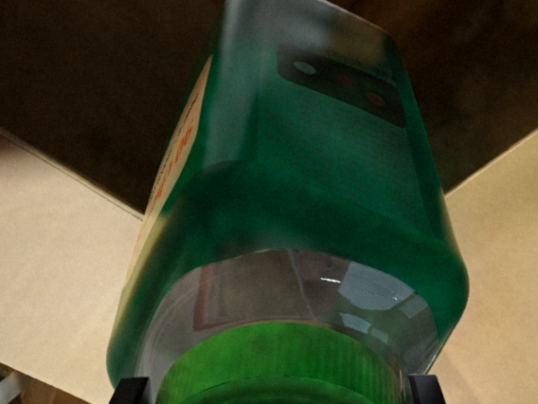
To face the container at (311, 118) head-on, the arm should shift in its camera frame up.
To line the gripper up with the container at (311, 118), it needs to move 0.3 in right.
The fingertips would draw level with the container at (311, 118) after a forward move of 1.8 in.
